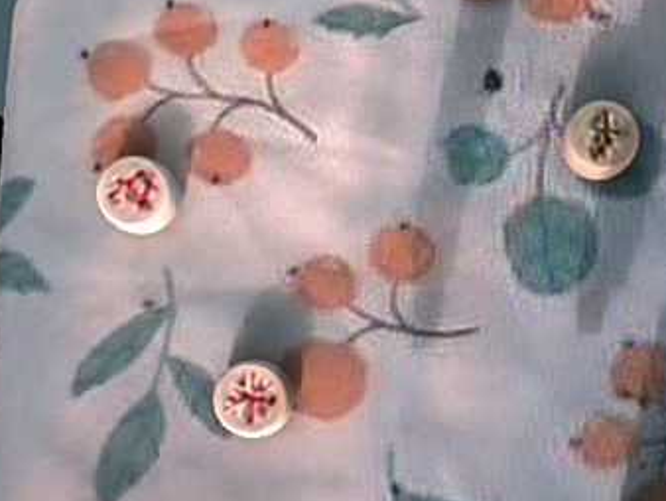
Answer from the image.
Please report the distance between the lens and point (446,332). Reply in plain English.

The camera is 0.196 m from point (446,332).

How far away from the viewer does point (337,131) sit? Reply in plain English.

Point (337,131) sits about 0.219 m away.

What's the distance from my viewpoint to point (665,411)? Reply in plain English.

The camera is 0.177 m from point (665,411).

